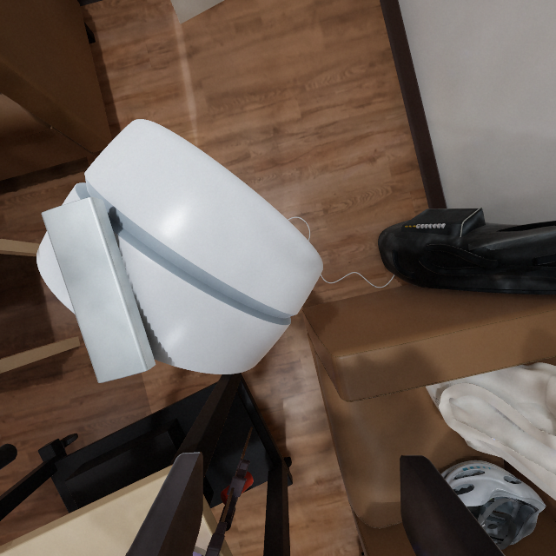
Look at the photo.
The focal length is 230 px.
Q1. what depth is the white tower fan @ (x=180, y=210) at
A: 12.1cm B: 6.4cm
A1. A: 12.1cm

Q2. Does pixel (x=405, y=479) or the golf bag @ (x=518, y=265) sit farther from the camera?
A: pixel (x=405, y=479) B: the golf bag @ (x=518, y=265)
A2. B: the golf bag @ (x=518, y=265)

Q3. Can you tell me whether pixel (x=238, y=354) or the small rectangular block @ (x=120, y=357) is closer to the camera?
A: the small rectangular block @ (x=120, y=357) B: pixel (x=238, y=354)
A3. A: the small rectangular block @ (x=120, y=357)

